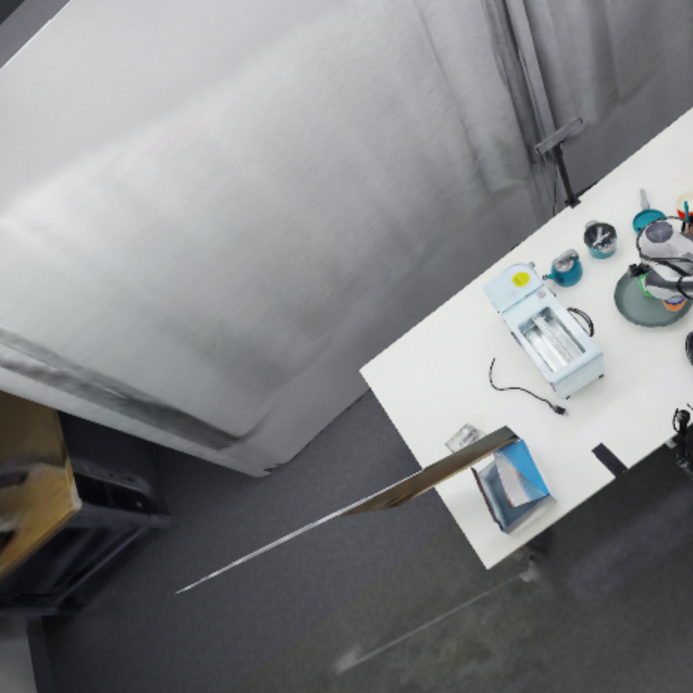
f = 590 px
Question: Could you estimate how far the toy box near (x=514, y=473) is from the camera?
A) 4.02 m
B) 8.68 m
C) 1.86 m
D) 18.77 m
Answer: C)

Question: Could you estimate how far point (x=608, y=371) is from the camera?
A) 2.00 m
B) 3.96 m
C) 1.02 m
Answer: A)

Question: Could you estimate how far the light blue toaster oven near (x=519, y=309) is from the camera?
A) 3.26 m
B) 5.27 m
C) 2.02 m
D) 1.25 m
Answer: C)

